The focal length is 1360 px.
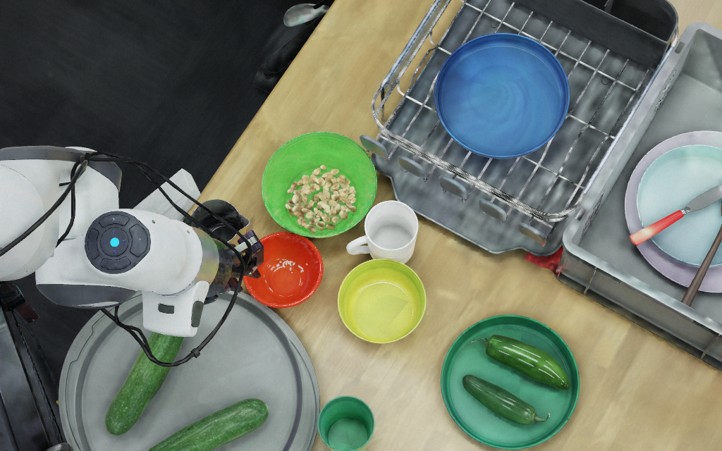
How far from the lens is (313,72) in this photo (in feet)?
6.635

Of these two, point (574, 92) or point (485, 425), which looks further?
point (574, 92)

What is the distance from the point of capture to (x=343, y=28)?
2.048 metres

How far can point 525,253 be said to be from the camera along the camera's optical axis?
191.5 cm

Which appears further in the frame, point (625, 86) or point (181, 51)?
point (181, 51)

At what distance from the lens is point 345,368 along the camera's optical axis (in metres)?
1.861

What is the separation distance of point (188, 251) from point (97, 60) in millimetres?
1450

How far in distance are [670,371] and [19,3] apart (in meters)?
1.730

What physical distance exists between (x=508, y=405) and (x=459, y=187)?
0.297 m

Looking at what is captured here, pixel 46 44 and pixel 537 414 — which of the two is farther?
pixel 46 44

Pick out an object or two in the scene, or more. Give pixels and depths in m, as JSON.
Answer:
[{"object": "blue plate", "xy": [484, 87], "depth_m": 1.912}, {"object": "yellow bowl", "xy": [400, 302], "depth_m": 1.890}, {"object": "dish rack", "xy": [405, 60], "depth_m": 1.928}, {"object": "long green vegetable", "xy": [183, 440], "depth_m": 1.784}, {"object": "green cup", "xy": [341, 432], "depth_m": 1.827}]

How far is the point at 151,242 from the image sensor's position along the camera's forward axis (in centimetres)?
146.2

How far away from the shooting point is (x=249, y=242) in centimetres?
169.1

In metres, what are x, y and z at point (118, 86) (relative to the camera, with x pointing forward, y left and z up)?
(2.867, 0.510, 0.293)

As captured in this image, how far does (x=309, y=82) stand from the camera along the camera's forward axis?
2017mm

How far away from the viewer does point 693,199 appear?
6.320 ft

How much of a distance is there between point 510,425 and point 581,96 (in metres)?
0.480

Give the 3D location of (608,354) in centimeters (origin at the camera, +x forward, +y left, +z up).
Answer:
(186.0, -33.8, -17.6)
